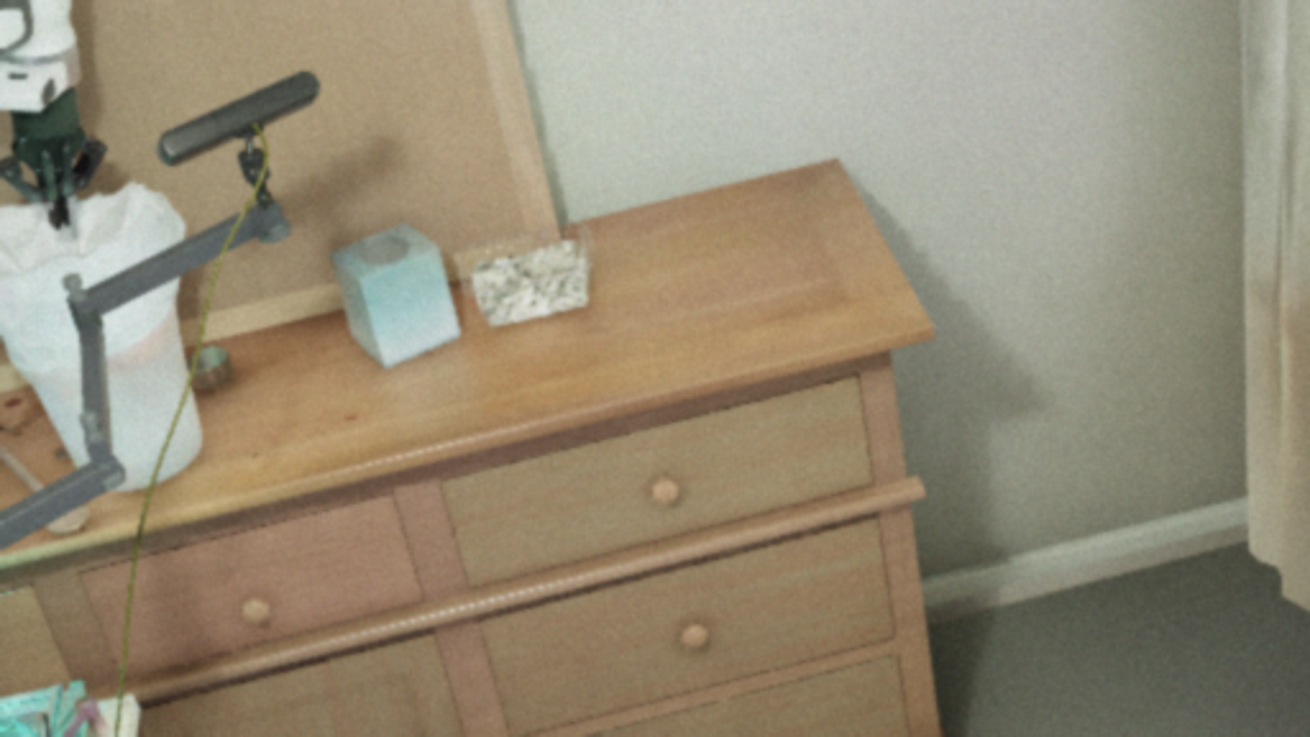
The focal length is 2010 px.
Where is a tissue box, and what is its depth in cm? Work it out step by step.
Pixel: (415, 303)
Opposite edges: (372, 235), (419, 352)
Span in the image = √((419 - 372)² + (352 - 235)²) = 126 px
Real span ≈ 17.1 cm
Distance from the camera = focal length × real span / span in the image = 2010 × 17.1 / 126 = 272.8 cm
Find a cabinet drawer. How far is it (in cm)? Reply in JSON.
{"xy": [303, 579], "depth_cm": 257.1}
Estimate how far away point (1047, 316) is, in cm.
312.9
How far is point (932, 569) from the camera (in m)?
3.346
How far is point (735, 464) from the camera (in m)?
2.610
